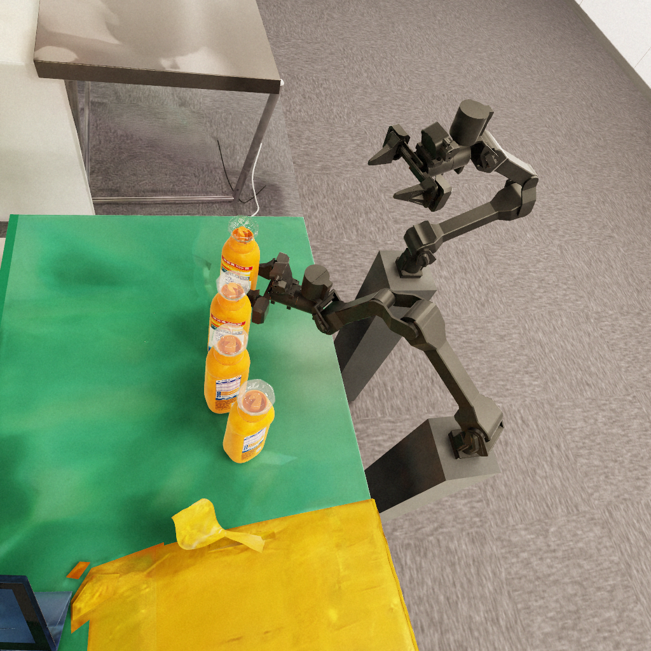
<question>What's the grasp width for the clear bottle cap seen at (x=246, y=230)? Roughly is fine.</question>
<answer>~6 cm</answer>
